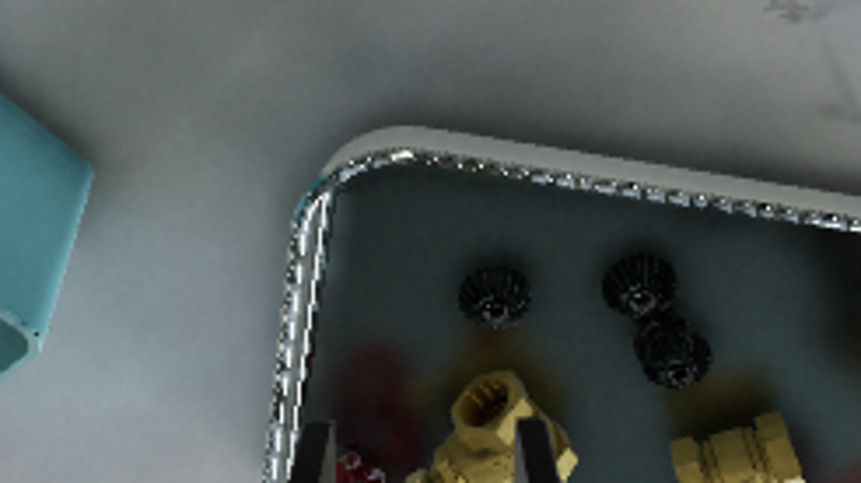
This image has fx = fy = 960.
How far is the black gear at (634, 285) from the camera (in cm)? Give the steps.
Physical span ≈ 2.0 cm
Opposite edges: (602, 292), (675, 278)
Span in pixels = √((675 - 602)² + (292 - 278)²) = 74 px
Distance = focal length × physical span / span in pixels = 960 × 2.0 / 74 = 25.9 cm
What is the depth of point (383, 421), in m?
0.316
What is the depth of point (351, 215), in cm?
26.1
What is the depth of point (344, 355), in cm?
29.6
